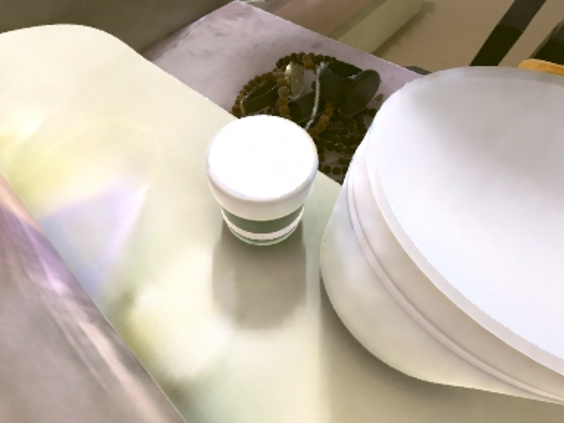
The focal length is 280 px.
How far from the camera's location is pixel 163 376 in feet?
0.260

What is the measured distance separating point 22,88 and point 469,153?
194mm

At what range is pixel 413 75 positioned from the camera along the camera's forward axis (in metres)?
0.297

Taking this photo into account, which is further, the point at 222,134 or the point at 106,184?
the point at 106,184

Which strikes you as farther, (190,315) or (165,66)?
(165,66)

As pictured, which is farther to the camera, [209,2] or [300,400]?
[209,2]

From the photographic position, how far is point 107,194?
0.104 m

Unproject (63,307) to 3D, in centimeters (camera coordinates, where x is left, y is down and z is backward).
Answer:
(5.1, 2.2, -6.2)

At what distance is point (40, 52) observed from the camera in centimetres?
14.4

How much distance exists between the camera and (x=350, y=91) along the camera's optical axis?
0.739 ft

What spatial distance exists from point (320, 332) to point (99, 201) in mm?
93

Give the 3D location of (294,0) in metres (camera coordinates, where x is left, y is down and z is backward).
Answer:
(-0.031, -0.670, -0.844)

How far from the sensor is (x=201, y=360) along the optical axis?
0.082 metres

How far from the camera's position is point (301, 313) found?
3.50 inches

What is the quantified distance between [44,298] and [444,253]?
0.255 feet

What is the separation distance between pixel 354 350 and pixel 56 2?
32.4cm

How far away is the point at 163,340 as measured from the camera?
83mm

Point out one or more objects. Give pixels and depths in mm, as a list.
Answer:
- brown bead necklace (279, 74): 236 mm
